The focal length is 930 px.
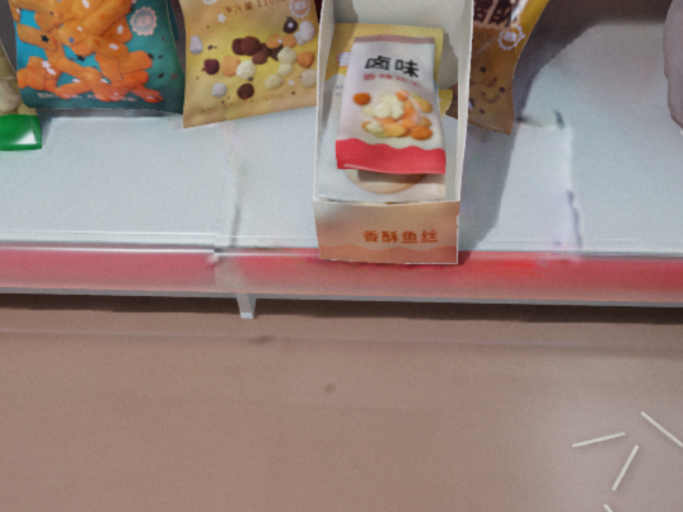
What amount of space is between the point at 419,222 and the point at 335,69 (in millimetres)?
143

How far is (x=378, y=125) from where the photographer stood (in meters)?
0.668

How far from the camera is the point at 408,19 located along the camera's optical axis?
0.748 meters

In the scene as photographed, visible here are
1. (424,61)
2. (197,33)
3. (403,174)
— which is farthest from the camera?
(197,33)

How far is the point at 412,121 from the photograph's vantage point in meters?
0.670

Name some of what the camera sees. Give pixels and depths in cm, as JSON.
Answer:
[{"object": "small snack packet", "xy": [401, 98], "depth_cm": 67.4}]

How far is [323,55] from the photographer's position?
2.368ft

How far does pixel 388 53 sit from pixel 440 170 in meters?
0.121

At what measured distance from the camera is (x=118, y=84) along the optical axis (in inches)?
30.29

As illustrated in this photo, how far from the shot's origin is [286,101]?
32.16 inches

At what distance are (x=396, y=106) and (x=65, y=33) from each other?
0.278 meters

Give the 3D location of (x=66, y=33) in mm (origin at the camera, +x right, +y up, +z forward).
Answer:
(-220, 178, 741)

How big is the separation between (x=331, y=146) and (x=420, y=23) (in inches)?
5.71

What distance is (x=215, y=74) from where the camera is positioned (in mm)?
783

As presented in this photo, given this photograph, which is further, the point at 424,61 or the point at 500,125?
the point at 500,125

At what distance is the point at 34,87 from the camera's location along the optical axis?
0.787 meters

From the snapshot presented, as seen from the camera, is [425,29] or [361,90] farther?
[425,29]

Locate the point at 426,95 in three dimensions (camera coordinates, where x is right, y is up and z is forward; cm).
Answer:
(6.2, 11.8, 68.6)
